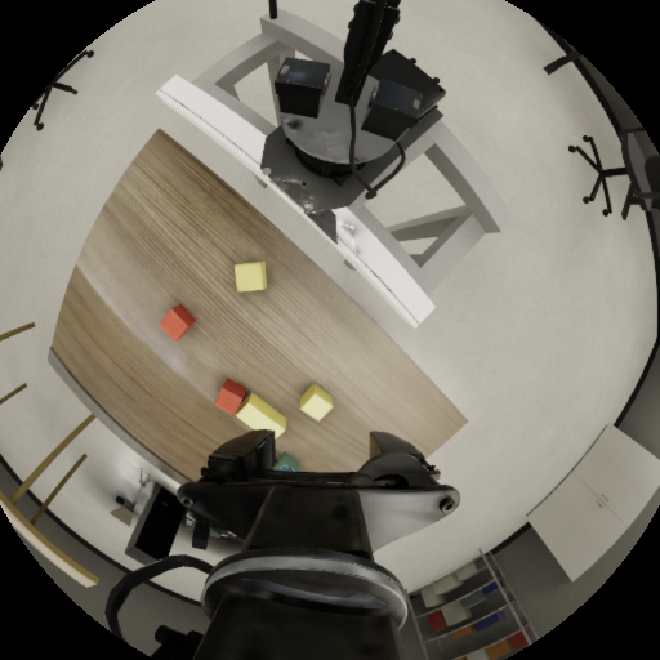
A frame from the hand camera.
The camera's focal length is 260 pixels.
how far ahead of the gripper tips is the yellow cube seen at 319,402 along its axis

16.2 cm.

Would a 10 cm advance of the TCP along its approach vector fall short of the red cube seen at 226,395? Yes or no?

Yes.

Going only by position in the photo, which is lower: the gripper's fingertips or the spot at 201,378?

The gripper's fingertips.

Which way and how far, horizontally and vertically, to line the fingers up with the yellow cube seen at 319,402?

Left: 0.8 cm, up: 0.2 cm.

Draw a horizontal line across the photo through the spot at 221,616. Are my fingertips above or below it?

Above.

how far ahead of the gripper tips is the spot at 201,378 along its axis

16.7 cm.

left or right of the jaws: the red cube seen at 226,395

Left.

